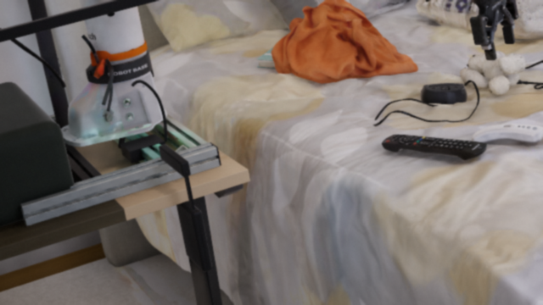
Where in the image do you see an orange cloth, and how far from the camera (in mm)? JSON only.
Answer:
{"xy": [348, 35], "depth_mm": 2654}

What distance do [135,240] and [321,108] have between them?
118.9 cm

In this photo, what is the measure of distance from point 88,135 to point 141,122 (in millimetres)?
109

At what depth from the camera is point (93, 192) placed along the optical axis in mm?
2023

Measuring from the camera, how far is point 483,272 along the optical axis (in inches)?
67.09

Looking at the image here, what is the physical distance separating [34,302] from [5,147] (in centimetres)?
144.1

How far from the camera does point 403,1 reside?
3.215 metres

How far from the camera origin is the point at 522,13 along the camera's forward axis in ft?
8.877

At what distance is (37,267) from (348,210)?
1758 millimetres

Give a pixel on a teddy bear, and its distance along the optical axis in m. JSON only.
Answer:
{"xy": [479, 66], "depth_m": 2.450}

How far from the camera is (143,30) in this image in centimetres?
331.6

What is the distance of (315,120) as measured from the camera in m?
2.401

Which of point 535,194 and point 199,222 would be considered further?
point 199,222

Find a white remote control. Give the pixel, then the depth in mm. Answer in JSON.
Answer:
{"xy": [488, 135], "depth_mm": 2095}

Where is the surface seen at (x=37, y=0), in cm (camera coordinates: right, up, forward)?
(-48.4, 31.5, 226.2)

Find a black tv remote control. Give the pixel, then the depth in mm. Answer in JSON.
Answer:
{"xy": [427, 146], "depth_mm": 2074}

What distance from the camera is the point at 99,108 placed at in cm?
218.9

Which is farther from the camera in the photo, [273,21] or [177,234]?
[273,21]

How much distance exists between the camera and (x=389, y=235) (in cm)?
196.7

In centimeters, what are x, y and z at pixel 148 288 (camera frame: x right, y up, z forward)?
(-37.1, -40.9, 328.4)

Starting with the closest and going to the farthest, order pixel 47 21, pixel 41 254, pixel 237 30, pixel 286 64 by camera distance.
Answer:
pixel 47 21, pixel 286 64, pixel 237 30, pixel 41 254
